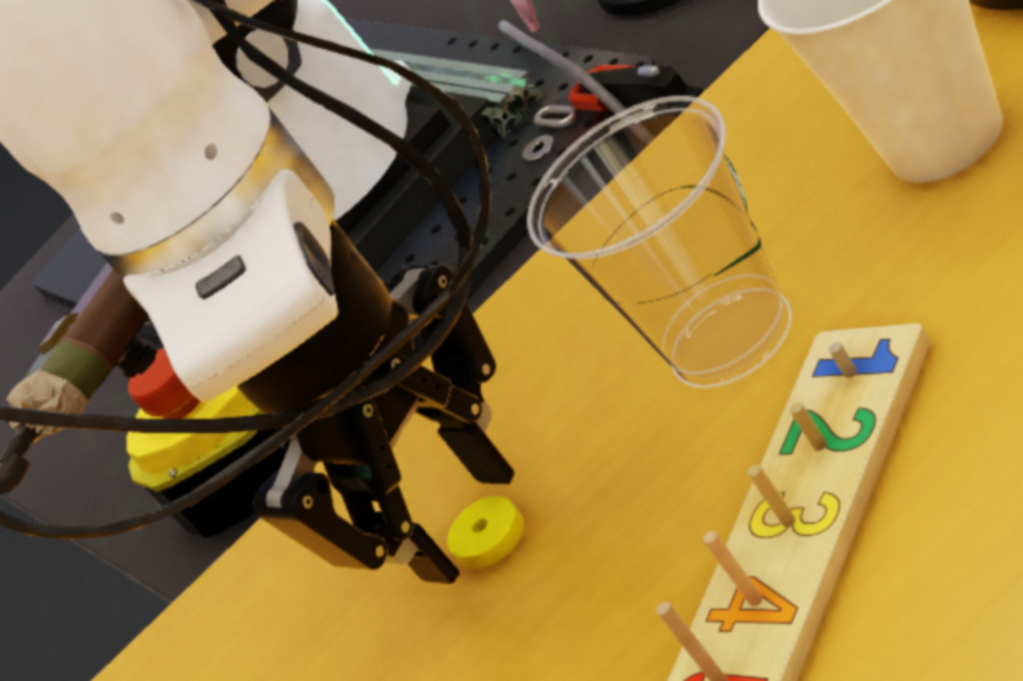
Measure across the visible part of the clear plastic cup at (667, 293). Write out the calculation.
True span ~ 12.7 cm
Opposite edges: (606, 120), (701, 388)
Span in pixels = sqrt((701 - 606)**2 + (388 - 120)**2) = 284 px
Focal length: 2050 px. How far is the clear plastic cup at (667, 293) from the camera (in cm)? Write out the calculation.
Depth = focal length * true span / span in pixels = 2050 * 12.7 / 284 = 91.7 cm
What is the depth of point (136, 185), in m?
0.758
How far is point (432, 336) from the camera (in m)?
0.816
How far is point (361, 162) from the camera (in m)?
1.267
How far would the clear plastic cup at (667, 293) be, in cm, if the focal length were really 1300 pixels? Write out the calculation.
Depth = focal length * true span / span in pixels = 1300 * 12.7 / 284 = 58.1 cm
